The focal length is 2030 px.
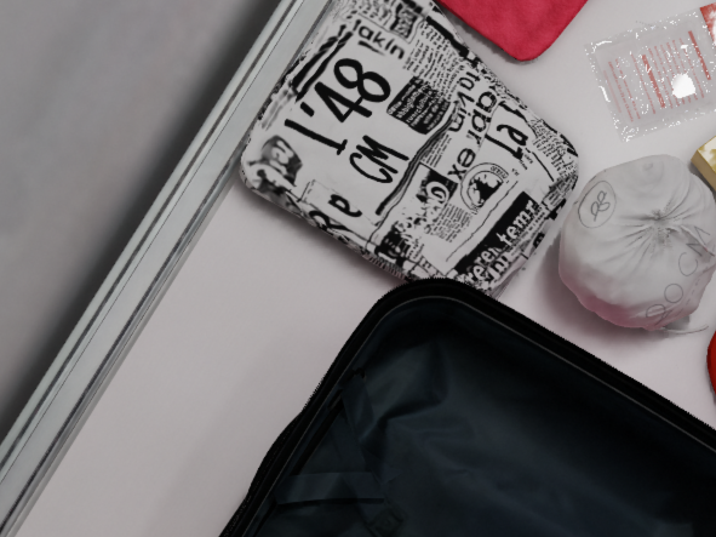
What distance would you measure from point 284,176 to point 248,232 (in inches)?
2.54

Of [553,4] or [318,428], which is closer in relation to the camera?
[318,428]

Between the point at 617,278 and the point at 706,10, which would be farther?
the point at 706,10

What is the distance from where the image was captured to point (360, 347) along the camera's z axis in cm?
176.1

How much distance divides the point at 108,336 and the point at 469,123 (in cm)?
38.9

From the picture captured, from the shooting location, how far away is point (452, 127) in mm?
1879

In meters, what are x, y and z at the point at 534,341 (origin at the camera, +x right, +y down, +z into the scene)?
(0.154, 0.063, 1.766)

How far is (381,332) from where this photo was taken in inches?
71.11

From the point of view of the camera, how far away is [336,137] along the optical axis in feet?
6.136

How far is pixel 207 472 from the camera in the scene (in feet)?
6.013

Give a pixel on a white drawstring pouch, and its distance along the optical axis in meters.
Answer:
[647, 216], 1.787 meters

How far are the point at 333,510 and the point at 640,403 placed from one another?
28.5 centimetres

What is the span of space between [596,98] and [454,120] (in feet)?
0.483

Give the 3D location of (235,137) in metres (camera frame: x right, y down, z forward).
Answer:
(-0.116, -0.124, 1.927)

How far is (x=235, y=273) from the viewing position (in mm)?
1878

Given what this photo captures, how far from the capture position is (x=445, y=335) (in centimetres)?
184.0

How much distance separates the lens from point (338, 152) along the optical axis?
1867mm

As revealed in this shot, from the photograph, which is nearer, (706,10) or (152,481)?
(152,481)
